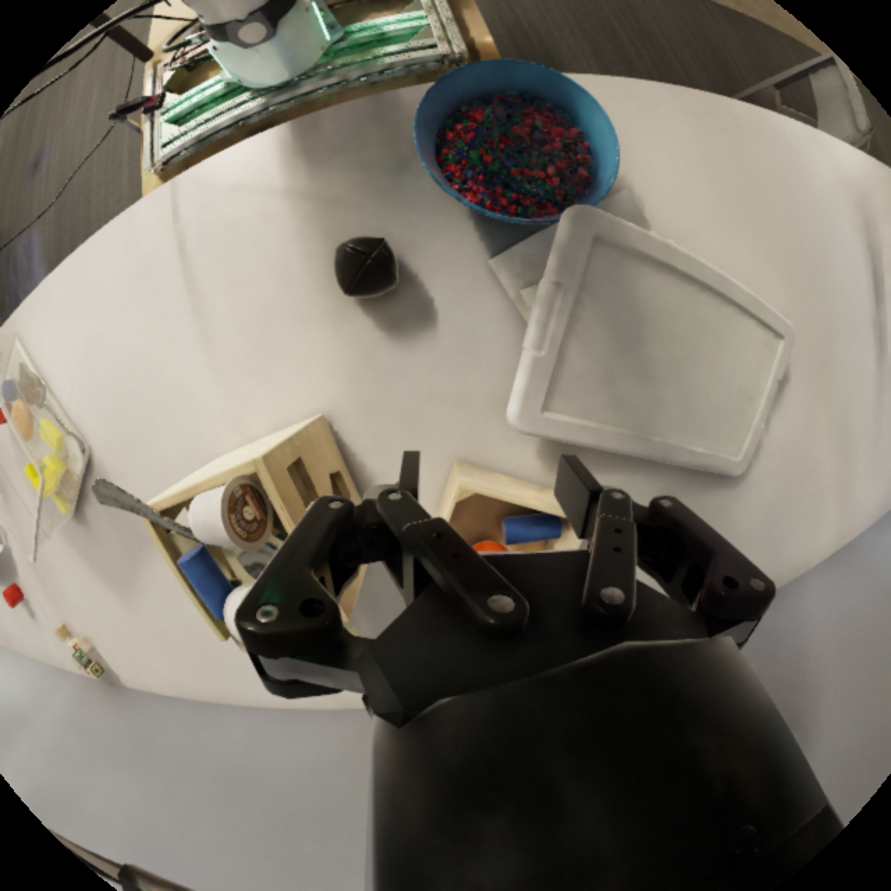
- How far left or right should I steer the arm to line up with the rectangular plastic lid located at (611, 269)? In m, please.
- Close to 0.120 m right.
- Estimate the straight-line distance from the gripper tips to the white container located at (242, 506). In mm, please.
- Roughly 158 mm.
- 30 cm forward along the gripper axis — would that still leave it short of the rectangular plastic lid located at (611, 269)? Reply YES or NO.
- NO
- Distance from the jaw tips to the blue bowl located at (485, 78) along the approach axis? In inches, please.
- 7.0 in forward.
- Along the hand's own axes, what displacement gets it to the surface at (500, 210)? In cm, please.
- You'd move 3.2 cm right, 15.6 cm up and 16.9 cm forward.
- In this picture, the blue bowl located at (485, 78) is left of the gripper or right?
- Right for the blue bowl located at (485, 78).
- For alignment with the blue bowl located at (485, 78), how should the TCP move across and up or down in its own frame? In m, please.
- Go 0.022 m right and 0.298 m up.
